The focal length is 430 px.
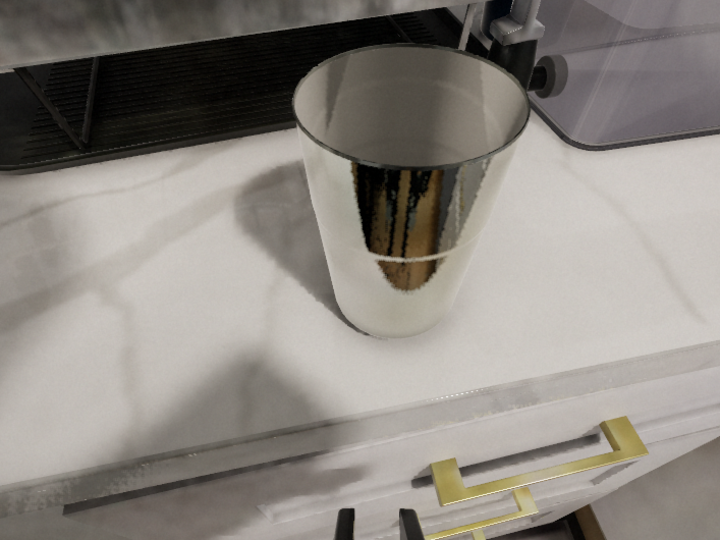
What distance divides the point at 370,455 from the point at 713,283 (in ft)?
0.620

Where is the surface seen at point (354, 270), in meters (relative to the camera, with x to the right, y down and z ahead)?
(-0.002, 0.000, 0.146)

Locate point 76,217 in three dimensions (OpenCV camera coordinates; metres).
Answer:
(-0.153, -0.028, 0.235)

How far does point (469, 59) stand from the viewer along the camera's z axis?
0.141m

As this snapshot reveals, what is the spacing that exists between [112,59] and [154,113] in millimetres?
93

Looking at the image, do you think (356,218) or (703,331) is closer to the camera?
(356,218)

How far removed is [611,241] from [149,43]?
25.0 centimetres

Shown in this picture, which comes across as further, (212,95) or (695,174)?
(212,95)

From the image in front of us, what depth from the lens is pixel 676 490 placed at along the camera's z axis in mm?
623

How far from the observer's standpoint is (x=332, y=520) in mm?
337

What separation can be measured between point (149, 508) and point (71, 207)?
0.538ft

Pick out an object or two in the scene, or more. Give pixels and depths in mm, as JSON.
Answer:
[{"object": "cup", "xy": [388, 145], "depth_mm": 173}]

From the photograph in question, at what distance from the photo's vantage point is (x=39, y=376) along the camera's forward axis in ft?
0.581

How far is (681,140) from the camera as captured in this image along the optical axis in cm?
27.5

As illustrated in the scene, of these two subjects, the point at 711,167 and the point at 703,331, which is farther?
the point at 711,167

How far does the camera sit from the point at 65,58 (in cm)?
20.2

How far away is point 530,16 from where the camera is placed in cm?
23.4

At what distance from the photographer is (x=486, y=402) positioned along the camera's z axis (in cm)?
18.4
